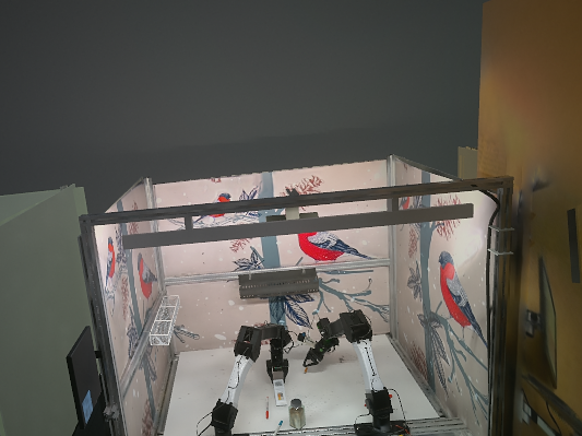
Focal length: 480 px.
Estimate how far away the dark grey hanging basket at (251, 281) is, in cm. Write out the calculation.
Actual size ~ 40.6 cm
Edges: (239, 284), (317, 277)
Apparent size = sqrt((317 - 239)**2 + (284 - 277)**2) = 78 px
Depth = focal length * actual size / apparent size = 480 * 40.6 / 78 = 249.8 cm
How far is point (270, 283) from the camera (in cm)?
249.1
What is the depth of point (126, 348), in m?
1.80
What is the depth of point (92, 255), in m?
1.41
